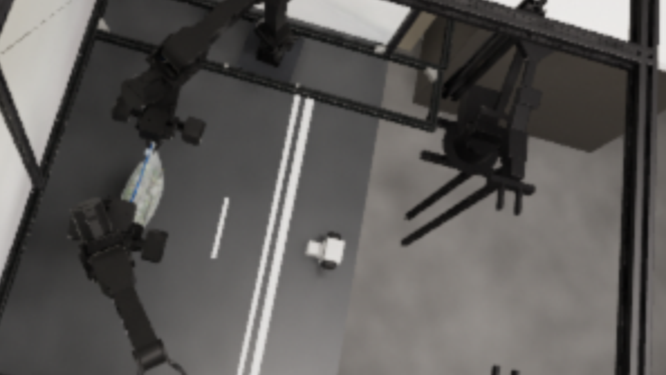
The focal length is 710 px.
[request] quick q: the spot at (66, 209) farther from cam than the spot at (451, 158)? Answer yes or no.
[reply] no
[request] Work out how far the spot at (229, 299) is from the spot at (312, 131). I need it in cm. A rough figure will do. Reply in plain English.
[reply] Estimated: 47 centimeters.
[request] Compared with the spot at (617, 72), is the spot at (312, 131) closer to the camera? Answer yes or no.
[reply] yes
[request] Checking: how far is the spot at (171, 194) from my camera right now, in cm? A rough figure will do. Reply in plain English.
[reply] 162 centimeters.
[request] What's the depth of the spot at (229, 299) in this frame, in cm? A rough figure will do. Reply in plain English.
[reply] Around 158 centimeters.
